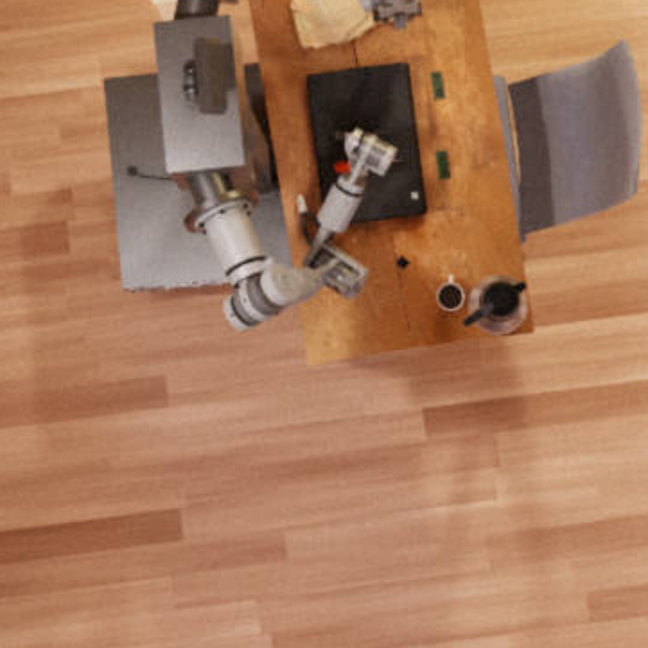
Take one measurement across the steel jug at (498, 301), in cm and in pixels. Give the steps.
Real size ≈ 14.9 cm
Edge pixels: (489, 333), (506, 276)
Size in the image = sqrt((506 - 489)^2 + (333 - 276)^2) = 59 px
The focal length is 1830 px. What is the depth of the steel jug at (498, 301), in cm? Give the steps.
Distance = focal length * real size / size in the image = 1830 * 14.9 / 59 = 462.2 cm
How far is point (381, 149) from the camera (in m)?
4.043
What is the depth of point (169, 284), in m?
4.813
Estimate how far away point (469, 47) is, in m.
4.509
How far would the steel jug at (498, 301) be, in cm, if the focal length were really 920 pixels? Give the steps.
Distance = focal length * real size / size in the image = 920 * 14.9 / 59 = 232.3 cm
